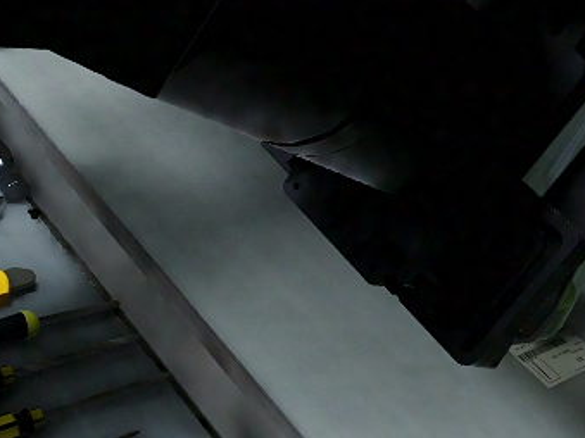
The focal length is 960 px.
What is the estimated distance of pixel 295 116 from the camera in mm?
211

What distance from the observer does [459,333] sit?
0.890ft

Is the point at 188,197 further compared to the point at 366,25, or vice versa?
the point at 188,197

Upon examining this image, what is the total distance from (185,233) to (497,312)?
0.404m

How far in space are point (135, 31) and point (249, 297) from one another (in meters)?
0.465

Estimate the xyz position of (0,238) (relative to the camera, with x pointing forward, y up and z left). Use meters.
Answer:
(0.782, -0.016, 0.231)

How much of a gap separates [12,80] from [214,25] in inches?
23.89

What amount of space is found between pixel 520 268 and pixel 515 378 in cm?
36.0

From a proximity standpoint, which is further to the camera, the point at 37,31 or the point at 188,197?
the point at 188,197

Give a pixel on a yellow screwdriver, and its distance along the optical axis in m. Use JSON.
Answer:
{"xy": [30, 419], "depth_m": 0.625}

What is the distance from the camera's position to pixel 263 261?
644 mm

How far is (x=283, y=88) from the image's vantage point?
0.657 feet

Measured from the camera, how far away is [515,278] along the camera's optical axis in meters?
0.264

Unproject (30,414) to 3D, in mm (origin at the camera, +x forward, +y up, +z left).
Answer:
(626, -126, 168)

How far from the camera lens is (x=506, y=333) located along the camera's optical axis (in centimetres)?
26.6

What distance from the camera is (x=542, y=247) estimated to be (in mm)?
261

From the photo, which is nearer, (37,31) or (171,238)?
(37,31)

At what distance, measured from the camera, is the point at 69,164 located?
68.6cm
